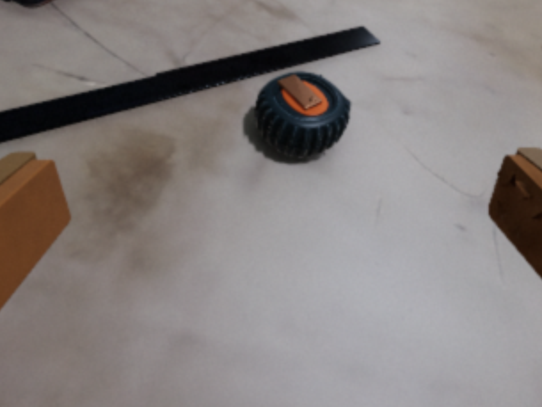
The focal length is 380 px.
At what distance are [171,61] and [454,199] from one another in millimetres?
271

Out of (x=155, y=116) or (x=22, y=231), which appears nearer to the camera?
(x=22, y=231)

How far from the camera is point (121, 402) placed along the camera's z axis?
0.204 metres

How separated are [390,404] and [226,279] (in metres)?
0.110

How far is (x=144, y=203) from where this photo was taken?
259mm

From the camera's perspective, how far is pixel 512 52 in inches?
16.24

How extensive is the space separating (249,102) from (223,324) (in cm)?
18.1

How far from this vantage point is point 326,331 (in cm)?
23.1

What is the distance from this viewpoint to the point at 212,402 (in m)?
0.208

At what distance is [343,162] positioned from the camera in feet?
0.974

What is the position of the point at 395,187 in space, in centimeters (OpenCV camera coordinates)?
(9.8, -1.5, 29.0)

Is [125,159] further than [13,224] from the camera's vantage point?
Yes

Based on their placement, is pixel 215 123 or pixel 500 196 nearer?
pixel 500 196

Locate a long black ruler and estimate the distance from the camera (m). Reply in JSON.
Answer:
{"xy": [16, 123], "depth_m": 0.275}

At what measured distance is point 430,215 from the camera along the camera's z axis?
0.921 feet

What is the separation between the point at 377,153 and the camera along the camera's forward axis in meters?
0.306

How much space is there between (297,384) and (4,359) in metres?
0.148

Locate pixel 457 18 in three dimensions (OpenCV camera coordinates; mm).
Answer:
(239, -237, 439)
